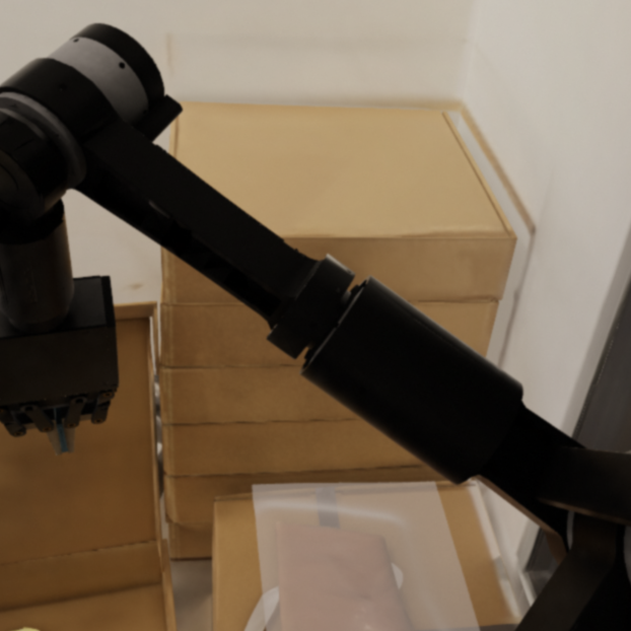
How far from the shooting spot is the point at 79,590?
1.10 m

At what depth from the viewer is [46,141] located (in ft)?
1.37

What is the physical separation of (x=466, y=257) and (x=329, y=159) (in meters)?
0.21

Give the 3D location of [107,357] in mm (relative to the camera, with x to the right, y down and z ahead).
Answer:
(-142, 28, 588)

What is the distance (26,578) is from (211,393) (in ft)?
1.10

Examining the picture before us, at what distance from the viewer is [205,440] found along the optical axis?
100.8 centimetres

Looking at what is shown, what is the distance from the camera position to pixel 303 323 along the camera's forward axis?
432 millimetres

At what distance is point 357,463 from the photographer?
1061 millimetres

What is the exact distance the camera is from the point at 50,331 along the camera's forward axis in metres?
0.55

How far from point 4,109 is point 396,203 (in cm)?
55.4

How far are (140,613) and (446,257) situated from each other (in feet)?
1.94

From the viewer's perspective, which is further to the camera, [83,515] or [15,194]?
[83,515]

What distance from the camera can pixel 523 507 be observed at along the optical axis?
45.2cm

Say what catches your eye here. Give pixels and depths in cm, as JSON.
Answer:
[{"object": "stacked box", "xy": [335, 445], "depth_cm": 103.8}]

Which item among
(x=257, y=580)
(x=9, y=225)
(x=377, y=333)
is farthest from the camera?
(x=257, y=580)

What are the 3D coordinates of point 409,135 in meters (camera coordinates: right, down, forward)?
(0.120, -0.231, 1.054)

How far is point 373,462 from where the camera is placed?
1063mm

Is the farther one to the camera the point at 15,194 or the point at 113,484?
the point at 113,484
